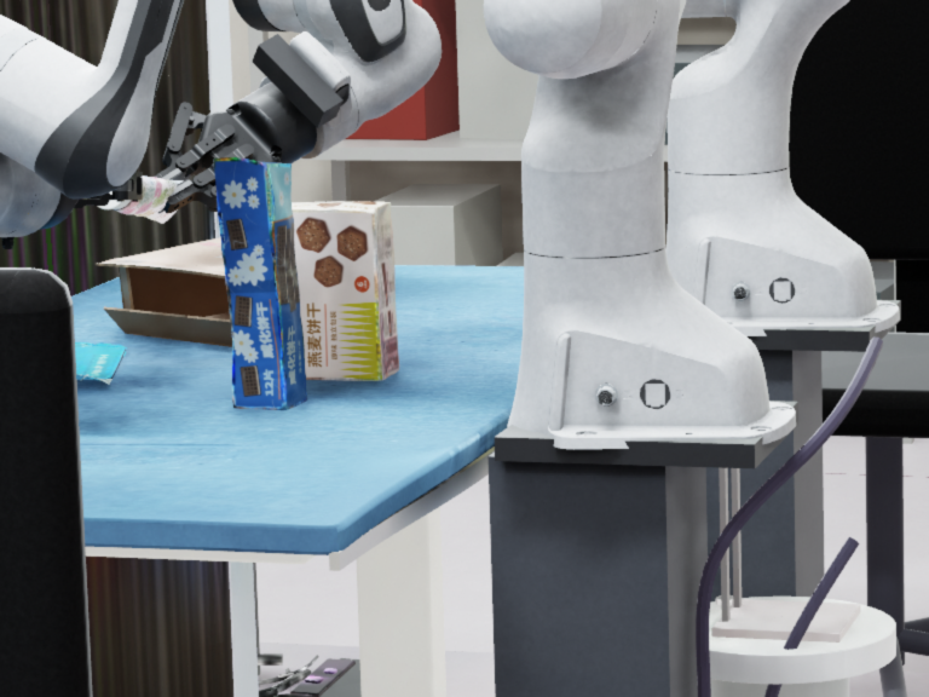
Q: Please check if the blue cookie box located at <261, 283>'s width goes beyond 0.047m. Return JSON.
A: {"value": true}
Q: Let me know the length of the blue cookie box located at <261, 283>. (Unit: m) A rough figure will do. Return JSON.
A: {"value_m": 0.2}
